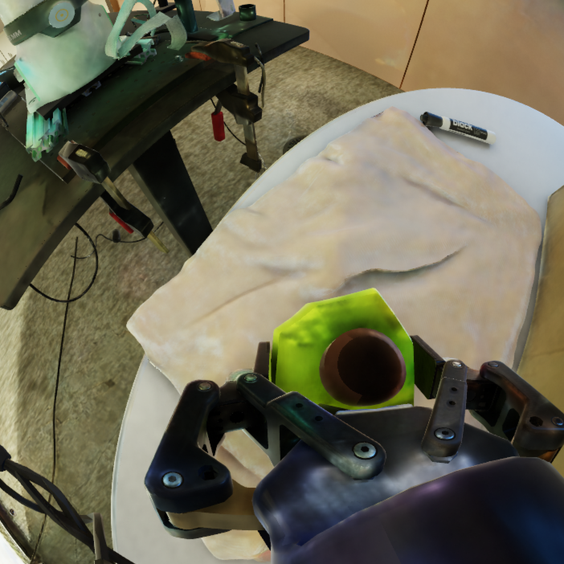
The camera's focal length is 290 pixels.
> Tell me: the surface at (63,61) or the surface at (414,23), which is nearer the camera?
surface at (63,61)
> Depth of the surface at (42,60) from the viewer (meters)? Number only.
0.189
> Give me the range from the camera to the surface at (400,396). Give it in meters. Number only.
0.134
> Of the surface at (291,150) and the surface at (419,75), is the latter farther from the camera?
yes
